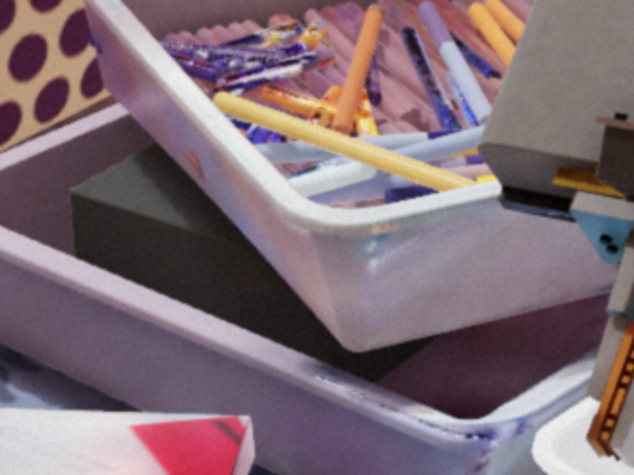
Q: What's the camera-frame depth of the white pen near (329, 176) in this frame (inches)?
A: 39.3 inches
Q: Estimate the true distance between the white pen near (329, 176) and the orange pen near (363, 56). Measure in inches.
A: 5.0 inches
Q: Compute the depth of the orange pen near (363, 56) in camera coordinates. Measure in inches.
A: 43.8 inches
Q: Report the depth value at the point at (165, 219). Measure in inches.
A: 42.6 inches
